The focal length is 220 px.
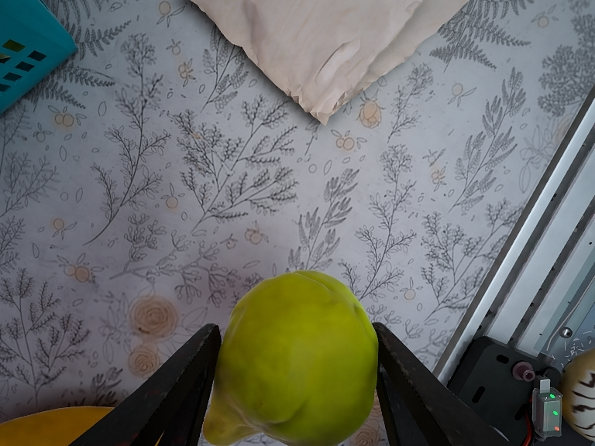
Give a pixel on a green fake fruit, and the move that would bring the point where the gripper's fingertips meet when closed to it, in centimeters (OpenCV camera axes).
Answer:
(284, 332), offset (-0.2, -1.5, -3.1)

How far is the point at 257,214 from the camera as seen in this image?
170mm

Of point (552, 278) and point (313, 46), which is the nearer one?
point (313, 46)

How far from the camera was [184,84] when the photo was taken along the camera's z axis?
6.25 inches

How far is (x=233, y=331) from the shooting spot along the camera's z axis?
0.073m

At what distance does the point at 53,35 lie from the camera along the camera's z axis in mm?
134

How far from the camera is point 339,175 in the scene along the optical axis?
168 millimetres

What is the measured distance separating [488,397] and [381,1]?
300 mm

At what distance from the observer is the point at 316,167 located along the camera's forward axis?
0.167m

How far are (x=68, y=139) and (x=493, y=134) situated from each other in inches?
12.48

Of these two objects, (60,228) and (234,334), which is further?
(60,228)

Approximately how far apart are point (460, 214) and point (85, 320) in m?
0.313

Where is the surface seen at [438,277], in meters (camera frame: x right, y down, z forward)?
(0.115, 0.044, 0.178)

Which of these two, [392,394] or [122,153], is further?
[122,153]

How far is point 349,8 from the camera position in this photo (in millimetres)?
136

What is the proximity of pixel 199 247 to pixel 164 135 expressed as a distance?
8.8 cm

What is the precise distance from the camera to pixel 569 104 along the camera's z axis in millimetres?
163

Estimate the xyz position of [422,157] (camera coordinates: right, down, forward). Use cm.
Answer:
(9.5, -5.0, 16.7)
